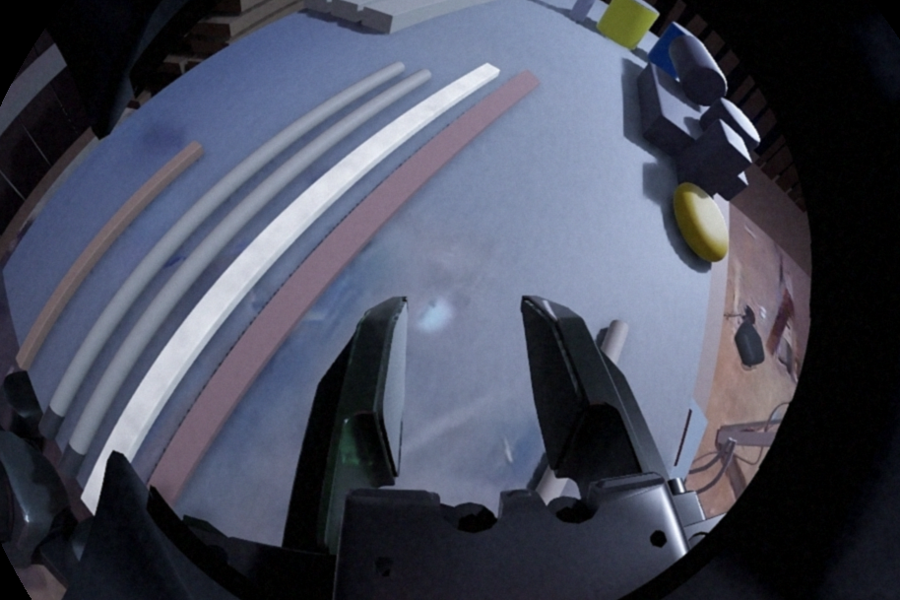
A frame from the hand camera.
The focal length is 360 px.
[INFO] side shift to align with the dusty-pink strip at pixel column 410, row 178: 0.035 m left.
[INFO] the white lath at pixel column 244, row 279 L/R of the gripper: Left.
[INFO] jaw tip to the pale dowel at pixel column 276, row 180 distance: 0.203 m.
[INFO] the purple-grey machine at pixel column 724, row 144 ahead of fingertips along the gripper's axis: 0.262 m.
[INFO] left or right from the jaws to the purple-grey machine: Right.
